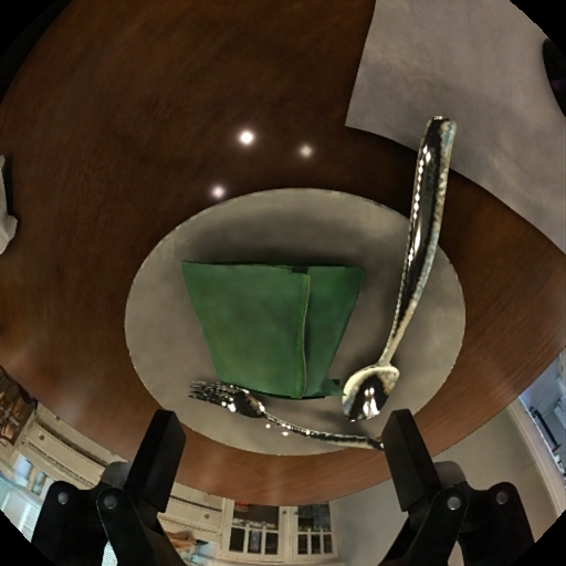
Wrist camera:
Need depth of the silver fork at pixel (243, 407) from the camera.
Answer:
18.3 centimeters
Between the silver spoon at pixel (426, 208) and the green packet at pixel (291, 333), which is further from where the shot was taken?
Answer:
The green packet
Is the spot at (506, 294) farther from the camera than the spot at (333, 166), or is it the other way around?
Answer:
The spot at (506, 294)
what's the real distance the silver spoon at pixel (426, 208) to the silver fork at pixel (243, 407)
Answer:
18.6 centimeters
